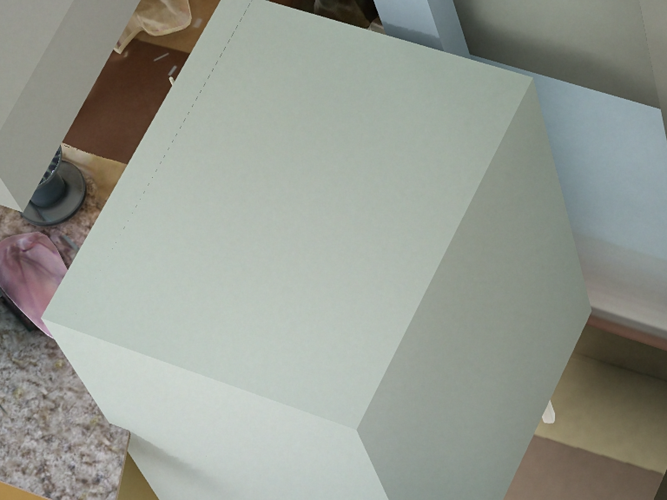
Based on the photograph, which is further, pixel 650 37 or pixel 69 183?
pixel 69 183

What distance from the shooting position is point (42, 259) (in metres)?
4.44

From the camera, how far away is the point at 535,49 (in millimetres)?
4139

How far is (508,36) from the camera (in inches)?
163.10

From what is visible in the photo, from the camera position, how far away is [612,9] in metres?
3.91

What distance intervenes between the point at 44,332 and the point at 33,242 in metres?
0.17

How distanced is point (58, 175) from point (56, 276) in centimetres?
19.1

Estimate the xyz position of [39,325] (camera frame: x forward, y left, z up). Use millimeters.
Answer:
(4404, 503, -129)

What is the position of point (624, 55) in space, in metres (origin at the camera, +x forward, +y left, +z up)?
(4.025, -0.455, 0.305)

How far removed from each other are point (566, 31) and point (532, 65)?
0.16 m

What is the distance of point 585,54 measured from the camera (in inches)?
160.61

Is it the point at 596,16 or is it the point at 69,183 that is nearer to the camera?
the point at 596,16

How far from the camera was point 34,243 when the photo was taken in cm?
446.6

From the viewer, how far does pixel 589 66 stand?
13.485 ft

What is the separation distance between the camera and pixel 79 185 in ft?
14.84

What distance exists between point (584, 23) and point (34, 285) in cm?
108.0

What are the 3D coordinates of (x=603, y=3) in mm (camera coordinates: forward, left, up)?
(3913, -410, 374)

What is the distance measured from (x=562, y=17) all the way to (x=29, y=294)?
3.485ft

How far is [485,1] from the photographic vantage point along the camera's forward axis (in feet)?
13.35

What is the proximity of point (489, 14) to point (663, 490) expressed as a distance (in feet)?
3.90
